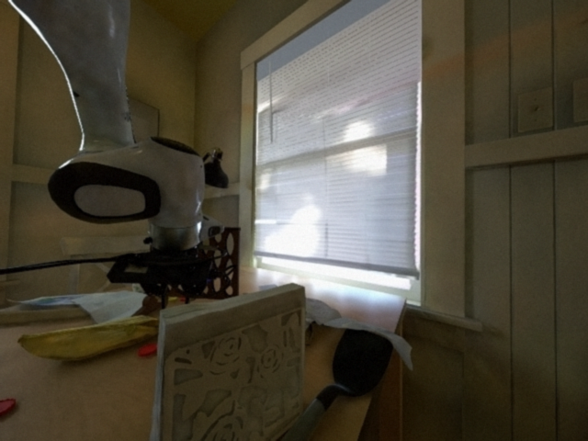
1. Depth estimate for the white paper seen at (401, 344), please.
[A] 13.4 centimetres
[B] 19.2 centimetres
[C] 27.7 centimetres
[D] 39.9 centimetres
D
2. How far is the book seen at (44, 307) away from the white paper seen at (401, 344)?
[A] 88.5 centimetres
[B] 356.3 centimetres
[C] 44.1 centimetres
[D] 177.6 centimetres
A
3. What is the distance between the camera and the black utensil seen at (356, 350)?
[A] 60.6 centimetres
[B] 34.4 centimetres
B
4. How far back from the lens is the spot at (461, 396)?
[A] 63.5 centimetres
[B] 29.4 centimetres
A
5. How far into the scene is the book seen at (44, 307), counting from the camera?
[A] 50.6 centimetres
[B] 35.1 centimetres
A
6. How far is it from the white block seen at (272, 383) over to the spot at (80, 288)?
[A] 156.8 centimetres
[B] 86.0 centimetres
A
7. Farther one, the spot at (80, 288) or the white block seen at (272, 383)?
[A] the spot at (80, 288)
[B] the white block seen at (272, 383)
A
